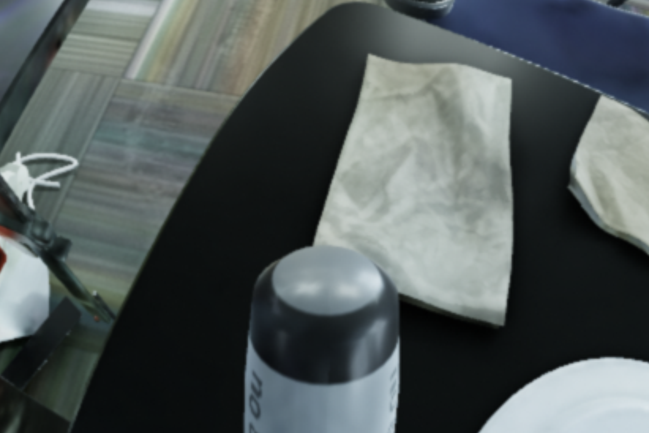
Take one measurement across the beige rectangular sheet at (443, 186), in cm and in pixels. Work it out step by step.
True size ≈ 10.7 cm
Edges: (339, 156), (513, 207)
Size in pixels = √((513 - 339)² + (207 - 156)²) = 181 px
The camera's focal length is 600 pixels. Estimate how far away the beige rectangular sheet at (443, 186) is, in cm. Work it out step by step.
Distance = focal length · true size / size in pixels = 600 · 10.7 / 181 = 35.5 cm
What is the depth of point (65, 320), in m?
0.979
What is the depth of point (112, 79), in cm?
133.3
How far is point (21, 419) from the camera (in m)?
0.505
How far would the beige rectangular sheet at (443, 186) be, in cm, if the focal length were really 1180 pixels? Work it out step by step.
Distance = focal length · true size / size in pixels = 1180 · 10.7 / 181 = 69.8 cm
